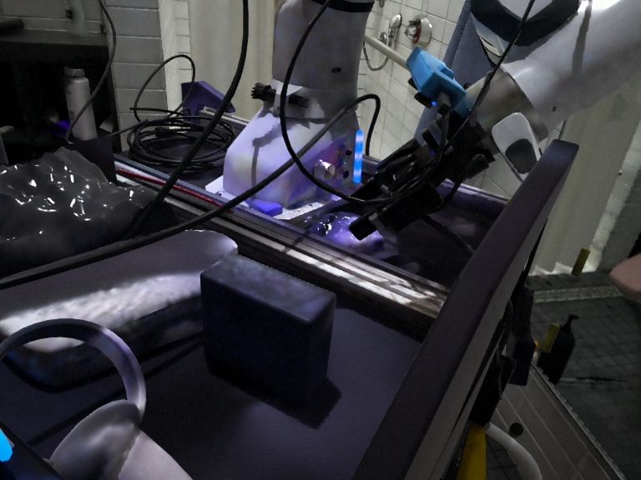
How much distance separates the camera from the small box seen at column 282, row 328? Give it in inches. Round it. Digits only.
Answer:
13
Depth to the spot at pixel column 227, row 248, please. Give it in inches. Round it. Digits only.
Answer:
19
Let me know whether the spot at pixel column 80, row 204 is farther from the camera than 30 inches.
Answer:
no
So how far is the spot at pixel column 406, row 442 from the small box seen at column 282, row 328? Give it in inches. Round it. Digits only.
Answer:
6
At what distance from the camera does the spot at pixel column 113, row 92 appear? Give it in inches. Round it. Digits only.
Answer:
59
Which has more distance from the camera: the spot at pixel column 332, row 287 or the spot at pixel column 406, row 442?
Answer:
spot at pixel column 332, row 287
